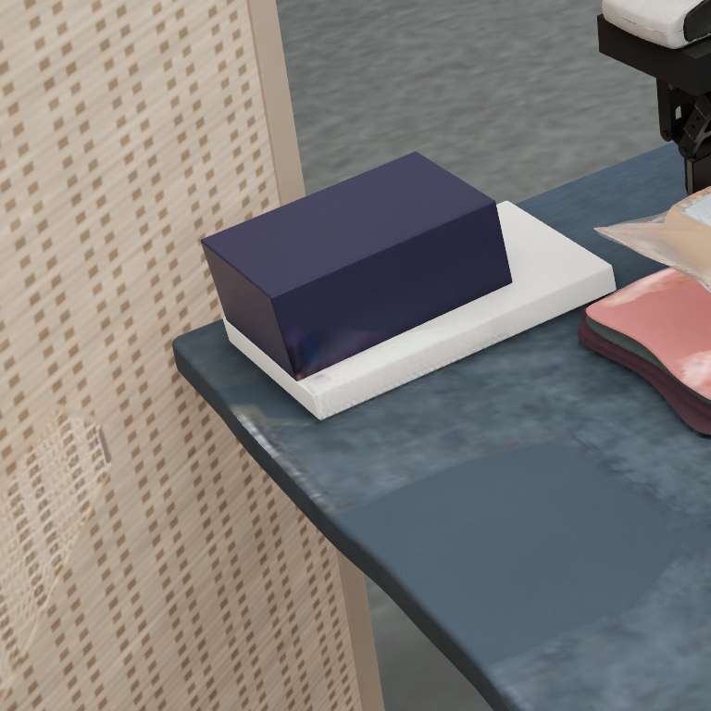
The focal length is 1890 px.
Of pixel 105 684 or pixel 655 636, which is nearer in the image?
pixel 655 636

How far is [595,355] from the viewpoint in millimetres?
1366

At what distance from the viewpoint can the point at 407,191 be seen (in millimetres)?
1395

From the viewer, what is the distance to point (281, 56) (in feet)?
4.91

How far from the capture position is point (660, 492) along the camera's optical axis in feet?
4.03

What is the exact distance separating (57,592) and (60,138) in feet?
1.12

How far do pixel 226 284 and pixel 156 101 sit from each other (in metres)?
0.14

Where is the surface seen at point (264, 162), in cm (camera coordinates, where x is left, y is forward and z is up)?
(7.3, 151.6, 15.4)

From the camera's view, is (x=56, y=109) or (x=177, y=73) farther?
(x=177, y=73)

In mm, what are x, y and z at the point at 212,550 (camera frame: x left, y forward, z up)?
(119, 1576, -162)

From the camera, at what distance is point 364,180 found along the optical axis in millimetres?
1417

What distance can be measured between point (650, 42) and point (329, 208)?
0.32 meters

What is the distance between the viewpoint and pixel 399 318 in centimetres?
136.7

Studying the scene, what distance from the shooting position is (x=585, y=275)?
1411 mm

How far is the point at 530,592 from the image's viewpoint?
1.16m

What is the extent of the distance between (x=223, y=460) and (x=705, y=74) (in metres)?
0.59
